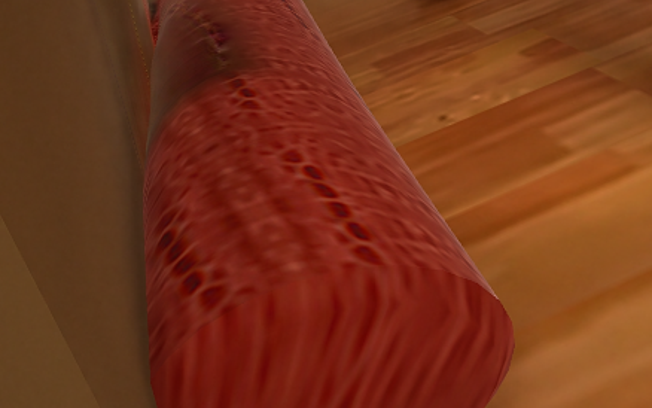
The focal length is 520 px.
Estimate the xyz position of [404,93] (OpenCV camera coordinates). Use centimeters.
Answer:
(4.6, -6.6, 30.8)

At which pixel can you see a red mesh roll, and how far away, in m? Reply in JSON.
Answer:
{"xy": [277, 176], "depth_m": 0.124}

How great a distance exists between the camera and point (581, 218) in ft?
0.703

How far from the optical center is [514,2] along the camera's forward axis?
364 mm

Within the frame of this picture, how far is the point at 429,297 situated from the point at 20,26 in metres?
0.085

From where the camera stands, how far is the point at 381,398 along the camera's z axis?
0.125 meters

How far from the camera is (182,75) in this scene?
185 mm

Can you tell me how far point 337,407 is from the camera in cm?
12.2

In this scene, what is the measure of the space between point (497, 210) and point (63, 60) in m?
0.185

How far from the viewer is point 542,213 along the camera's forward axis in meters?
0.220

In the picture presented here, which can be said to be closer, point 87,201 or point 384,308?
point 87,201

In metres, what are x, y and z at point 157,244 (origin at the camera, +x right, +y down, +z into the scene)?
(-0.043, 0.010, 0.132)

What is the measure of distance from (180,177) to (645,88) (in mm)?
238

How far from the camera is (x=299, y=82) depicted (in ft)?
0.539

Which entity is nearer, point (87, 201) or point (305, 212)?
point (87, 201)

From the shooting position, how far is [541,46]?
31.4 cm

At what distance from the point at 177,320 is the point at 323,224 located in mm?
36
